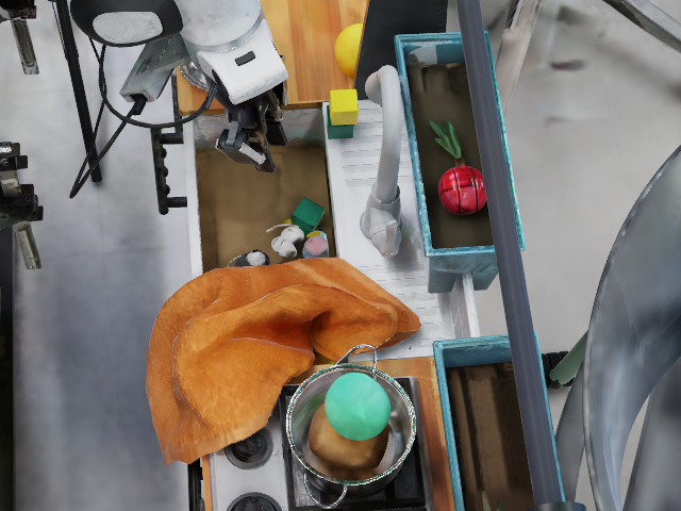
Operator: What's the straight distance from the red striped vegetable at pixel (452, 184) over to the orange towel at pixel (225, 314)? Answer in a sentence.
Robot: From the red striped vegetable at pixel (452, 184) to the orange towel at pixel (225, 314) it is 0.28 meters.
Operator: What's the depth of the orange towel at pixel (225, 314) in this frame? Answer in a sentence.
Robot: The orange towel at pixel (225, 314) sits 1.75 meters from the camera.
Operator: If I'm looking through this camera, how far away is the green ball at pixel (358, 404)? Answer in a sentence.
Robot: From the lens, the green ball at pixel (358, 404) is about 1.58 meters away.
